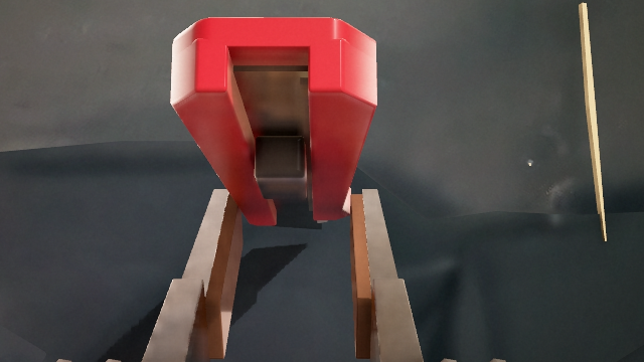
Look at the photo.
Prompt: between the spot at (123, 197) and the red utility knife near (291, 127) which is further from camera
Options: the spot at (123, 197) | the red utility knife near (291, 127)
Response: the spot at (123, 197)

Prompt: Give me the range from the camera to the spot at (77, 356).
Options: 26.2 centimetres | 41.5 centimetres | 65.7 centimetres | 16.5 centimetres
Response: 26.2 centimetres

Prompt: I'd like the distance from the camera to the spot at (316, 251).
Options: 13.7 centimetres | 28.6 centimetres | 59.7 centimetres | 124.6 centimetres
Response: 28.6 centimetres

